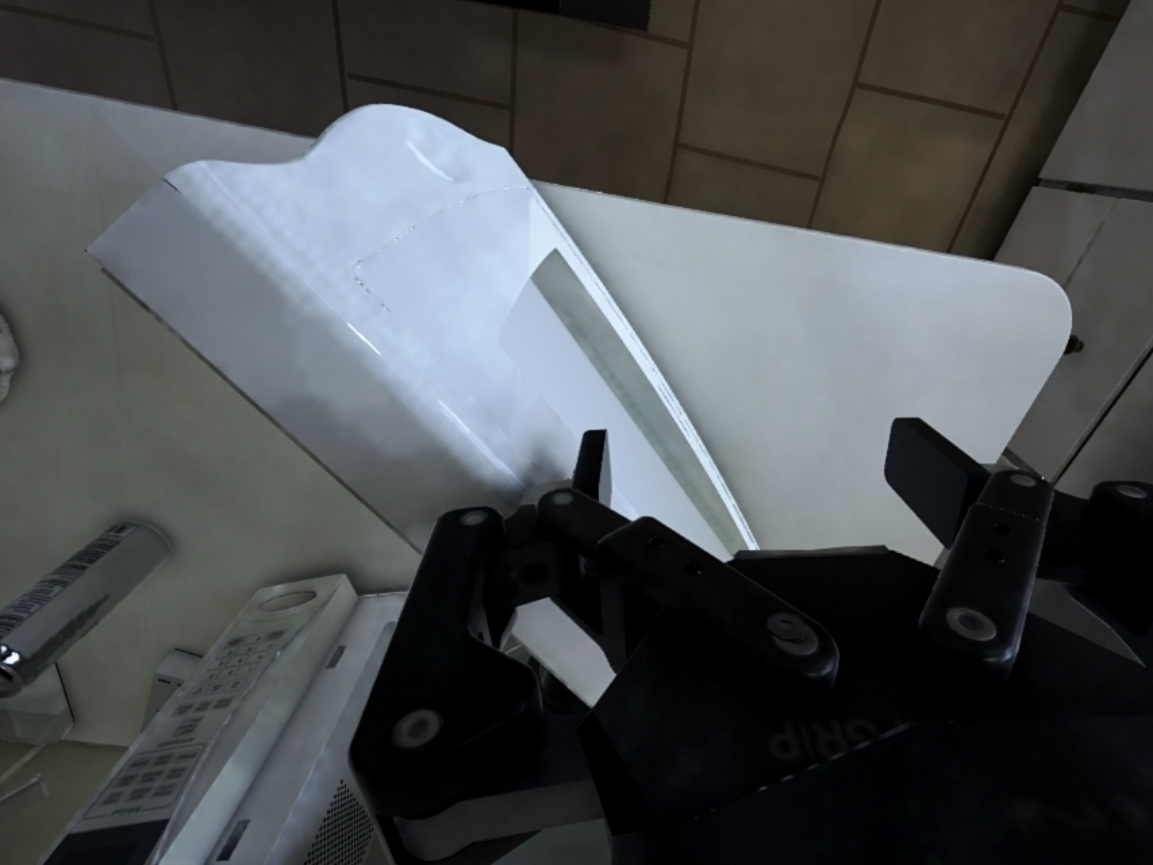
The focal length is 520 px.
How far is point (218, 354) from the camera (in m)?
0.118
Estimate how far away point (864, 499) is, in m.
0.525
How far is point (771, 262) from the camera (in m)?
0.408
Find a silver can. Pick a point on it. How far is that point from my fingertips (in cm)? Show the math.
Where the fingertips would meet: pixel (740, 432), depth ≈ 17.2 cm
Silver can: pixel (100, 579), depth ≈ 46.8 cm
Forward = object depth - fingertip depth = 46.8 - 17.2 = 29.6 cm
Right of the fingertips ≈ -51.5 cm
Down from the fingertips ≈ 13.1 cm
Straight-line distance = √(forward² + right² + down²) = √(29.6² + (-51.5)² + 13.1²) = 60.8 cm
